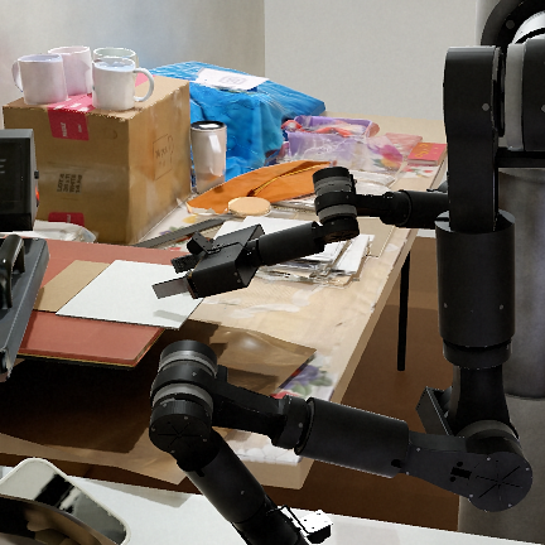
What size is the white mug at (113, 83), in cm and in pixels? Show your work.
True size ≈ 11.5 cm
Edges: (92, 83), (153, 83)
Apparent size = 153 - 92 = 61 px
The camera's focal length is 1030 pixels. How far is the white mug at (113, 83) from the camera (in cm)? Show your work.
Depth = focal length * true size / apparent size = 1030 * 11.5 / 61 = 194.2 cm
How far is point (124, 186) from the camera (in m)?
2.033
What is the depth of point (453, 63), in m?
0.965
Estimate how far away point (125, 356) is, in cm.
142.6
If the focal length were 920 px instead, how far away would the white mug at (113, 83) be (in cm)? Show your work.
Depth = focal length * true size / apparent size = 920 * 11.5 / 61 = 173.4 cm
